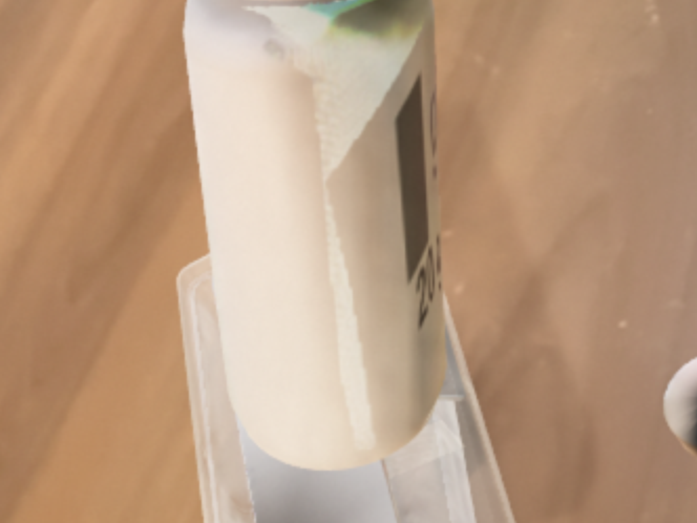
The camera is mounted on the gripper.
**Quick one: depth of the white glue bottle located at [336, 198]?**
159 mm.

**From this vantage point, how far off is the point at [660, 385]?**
371 mm.

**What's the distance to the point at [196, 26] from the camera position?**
159 mm.

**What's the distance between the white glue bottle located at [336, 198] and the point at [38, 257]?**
369 mm.

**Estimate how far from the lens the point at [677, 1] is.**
437 mm.

